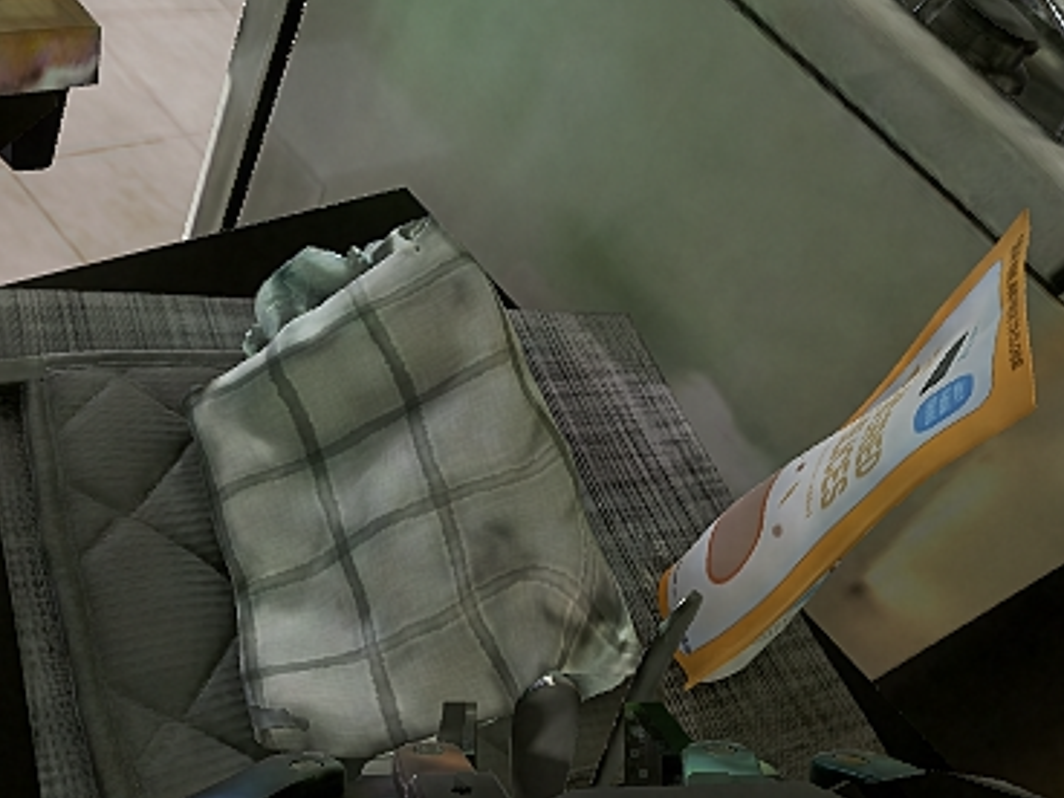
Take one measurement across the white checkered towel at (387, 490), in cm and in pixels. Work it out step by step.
True span ~ 12.2 cm
Edge pixels: (217, 539), (566, 439)
Span in the image = sqrt((566 - 217)**2 + (539 - 439)**2) = 363 px
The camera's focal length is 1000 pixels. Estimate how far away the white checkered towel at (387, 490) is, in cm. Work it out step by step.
Distance from the camera = focal length * true span / span in the image = 1000 * 12.2 / 363 = 33.6 cm
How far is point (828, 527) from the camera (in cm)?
33.0
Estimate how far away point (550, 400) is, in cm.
48.2
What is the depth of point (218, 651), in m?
0.327
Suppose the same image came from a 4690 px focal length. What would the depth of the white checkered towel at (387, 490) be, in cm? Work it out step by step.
Distance from the camera = focal length * true span / span in the image = 4690 * 12.2 / 363 = 157.6 cm
